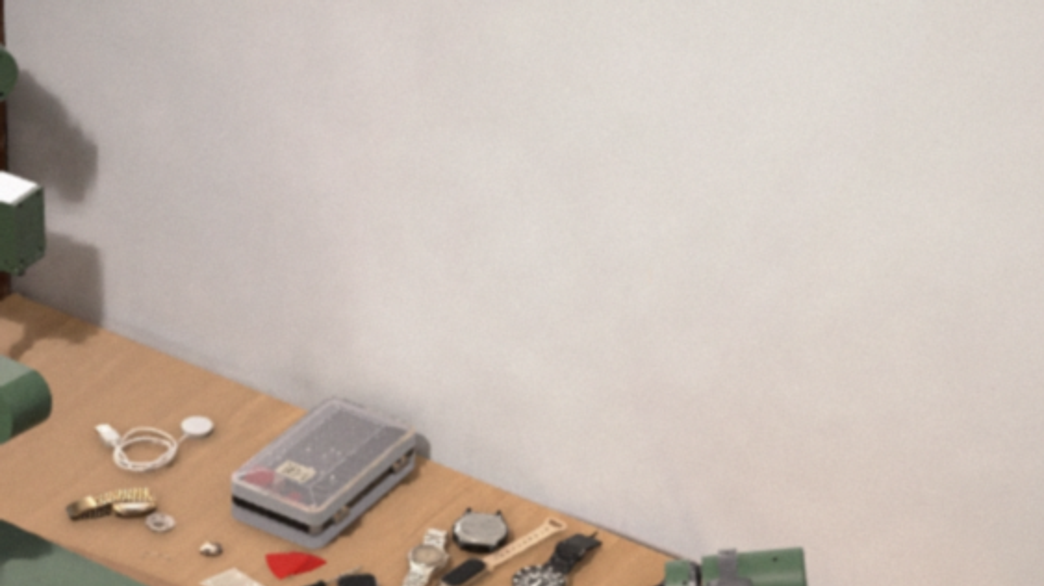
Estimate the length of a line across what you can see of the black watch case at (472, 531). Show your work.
Actual size ≈ 4.8 cm
Edge pixels: (452, 531), (507, 531)
Size in pixels = 507 − 452 = 55 px
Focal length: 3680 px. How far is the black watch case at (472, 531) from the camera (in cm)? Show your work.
Distance = focal length × actual size / size in pixels = 3680 × 4.8 / 55 = 321.2 cm
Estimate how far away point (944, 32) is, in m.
2.784
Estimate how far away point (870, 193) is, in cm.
289.3
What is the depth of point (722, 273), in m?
3.010
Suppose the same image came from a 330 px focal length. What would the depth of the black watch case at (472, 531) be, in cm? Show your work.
Distance = focal length × actual size / size in pixels = 330 × 4.8 / 55 = 28.8 cm
